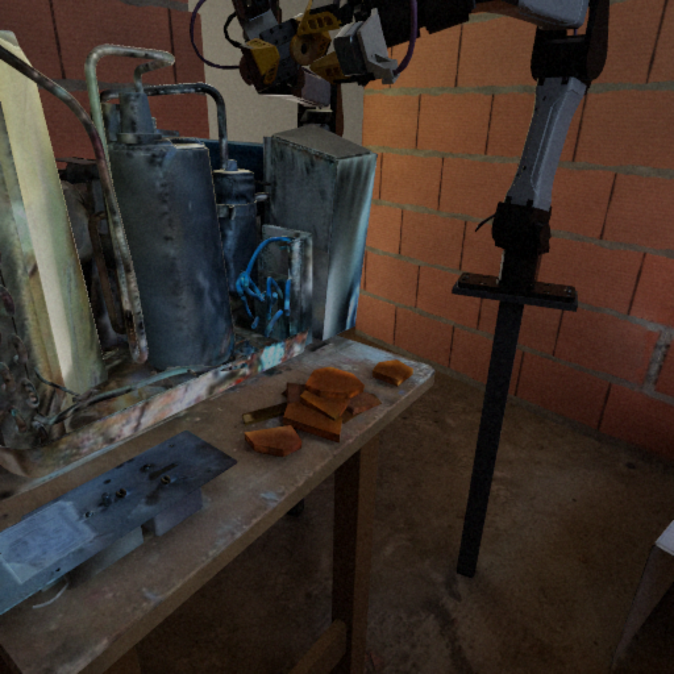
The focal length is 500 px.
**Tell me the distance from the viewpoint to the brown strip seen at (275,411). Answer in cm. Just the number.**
53.9

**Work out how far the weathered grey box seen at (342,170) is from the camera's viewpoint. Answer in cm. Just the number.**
57.5

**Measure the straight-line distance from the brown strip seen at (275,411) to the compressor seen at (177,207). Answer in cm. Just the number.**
23.6

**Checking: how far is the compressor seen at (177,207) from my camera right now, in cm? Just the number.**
51.0

